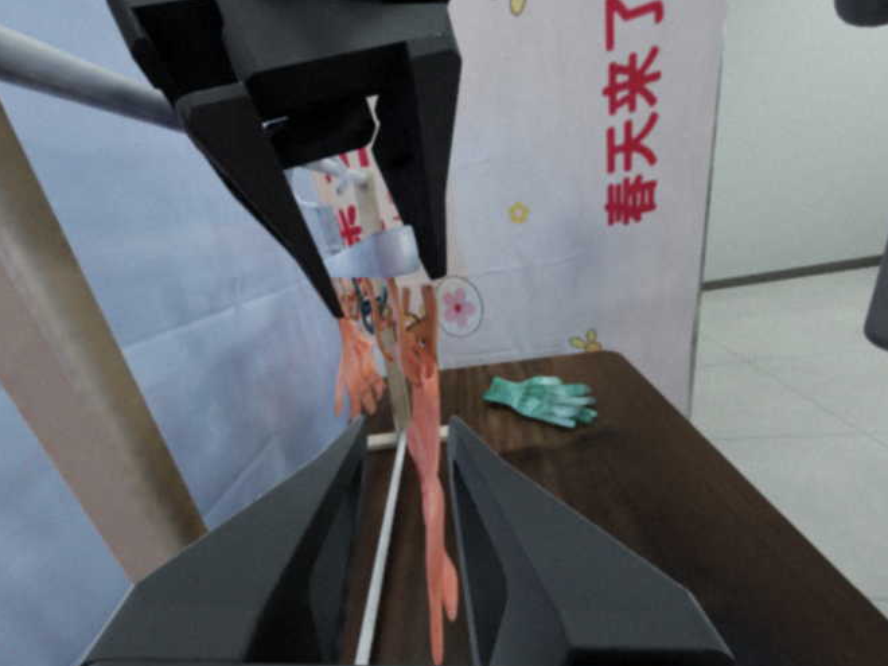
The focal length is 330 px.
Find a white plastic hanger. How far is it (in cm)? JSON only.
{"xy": [402, 253], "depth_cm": 12.6}
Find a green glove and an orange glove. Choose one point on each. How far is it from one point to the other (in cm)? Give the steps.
Green glove: pixel (541, 407), depth ≈ 59.8 cm
Orange glove: pixel (420, 425), depth ≈ 17.4 cm
Gap in the image plane ≈ 25.6 cm
Depth gap = 59.8 − 17.4 = 42.4 cm
Distance = √(gap in the image plane² + depth gap²) = √(25.6² + 42.4²) = 49.5 cm
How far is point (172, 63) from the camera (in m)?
0.105
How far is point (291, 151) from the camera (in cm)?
14.3
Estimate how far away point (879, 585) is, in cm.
82.7
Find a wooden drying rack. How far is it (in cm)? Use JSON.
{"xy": [55, 388], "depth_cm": 8.6}
